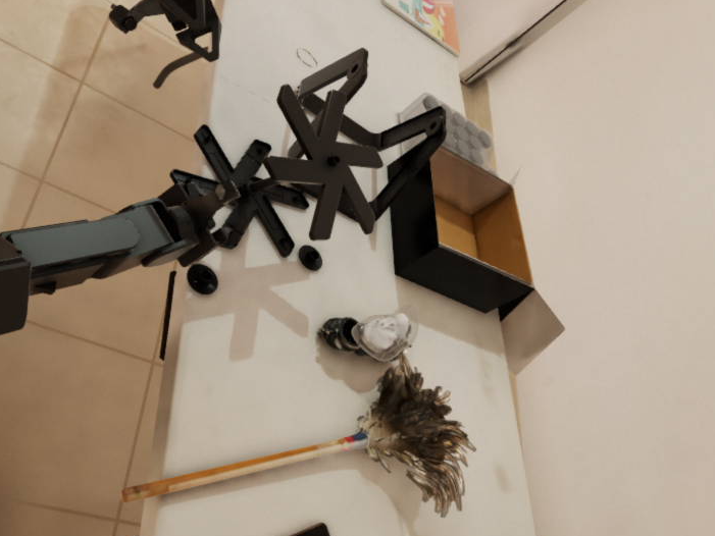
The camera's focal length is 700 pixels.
Roughly how much farther back than the point at x=277, y=218 is the colourful illustrated slab at x=422, y=1? Reply in plain English.
Measured from the camera, the colourful illustrated slab at x=422, y=1 sits behind the point at x=277, y=218 by 0.77 m.
Of the two, the point at x=354, y=167 and the point at x=272, y=382, which one is farther back? Reply in plain English.
Checking the point at x=354, y=167 against the point at x=272, y=382, the farther from the camera turns out to be the point at x=354, y=167.
Relative to the camera, is the point at x=413, y=59 nearer than the point at x=290, y=226?
no
I need the depth offset of the point at x=235, y=149 relative to the point at x=262, y=360, please. Reply in plain English.
Along the depth axis, the point at x=235, y=149 lies beyond the point at x=262, y=360 by 0.17 m.
Give me the range from the camera to the feather duster at x=429, y=439. Reply in plain English.
From where the picture was taken, the feather duster at x=429, y=439 is about 1.10 m away.
